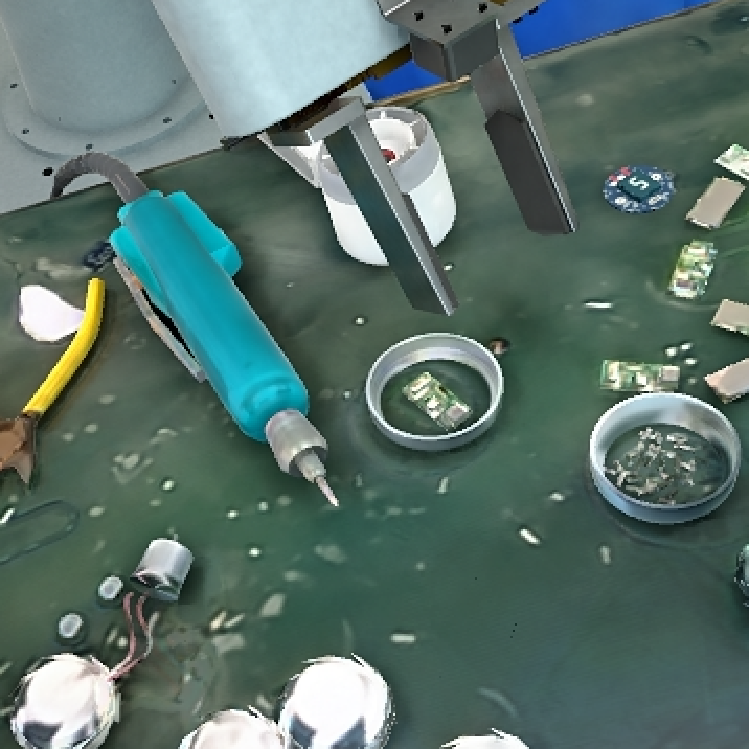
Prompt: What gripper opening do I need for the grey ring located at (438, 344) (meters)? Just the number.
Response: 0.059

